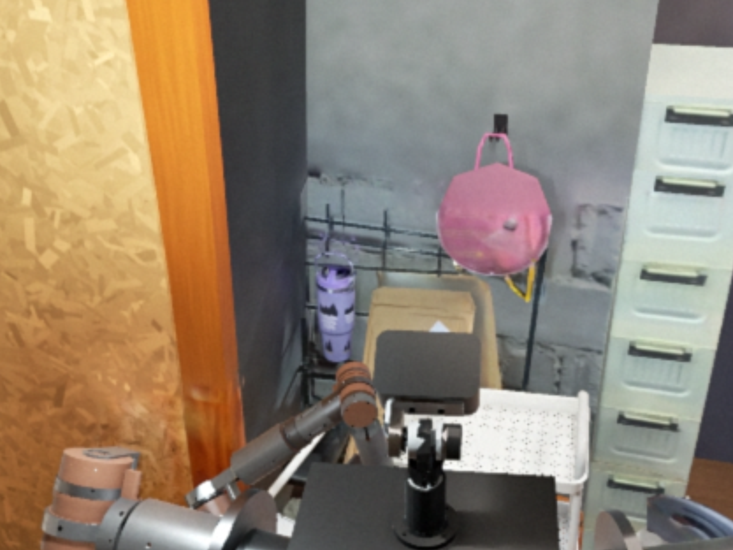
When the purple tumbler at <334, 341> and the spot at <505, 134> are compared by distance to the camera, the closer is the spot at <505, 134>.
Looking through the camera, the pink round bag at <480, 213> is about 6.1 ft away.
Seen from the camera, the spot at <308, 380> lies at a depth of 7.5 ft.
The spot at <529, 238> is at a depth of 6.1 ft.
